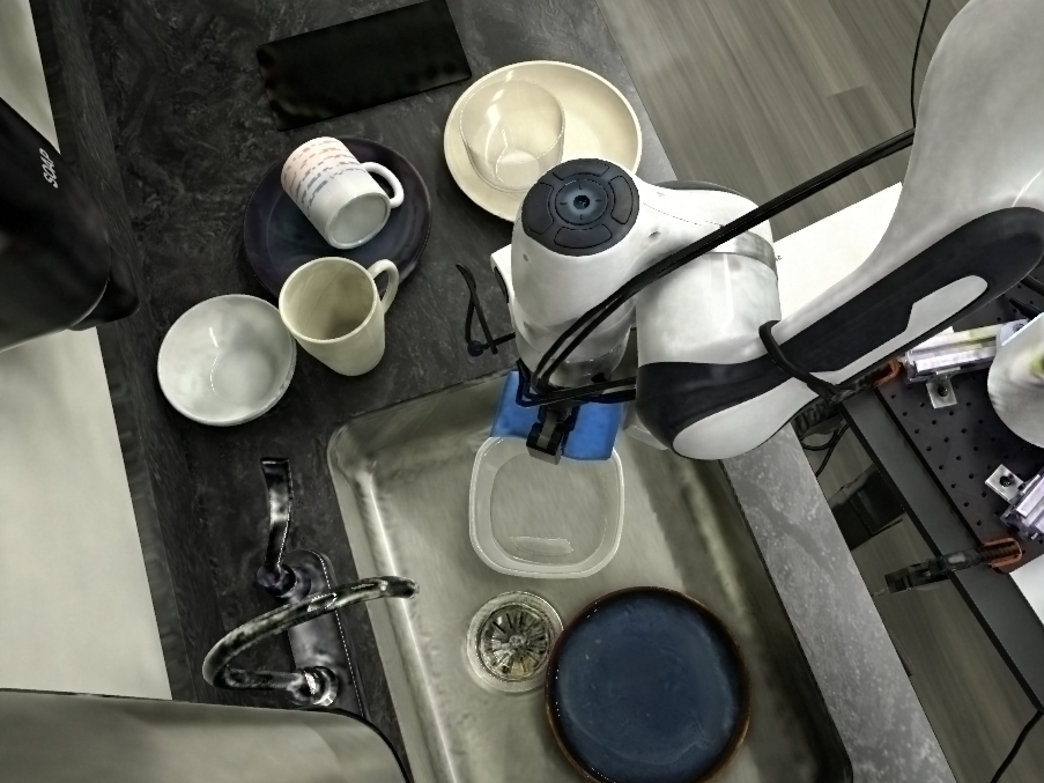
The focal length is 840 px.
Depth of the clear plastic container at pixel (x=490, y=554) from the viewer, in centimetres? 94.8cm
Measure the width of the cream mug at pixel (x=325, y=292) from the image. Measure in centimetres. 9.9cm
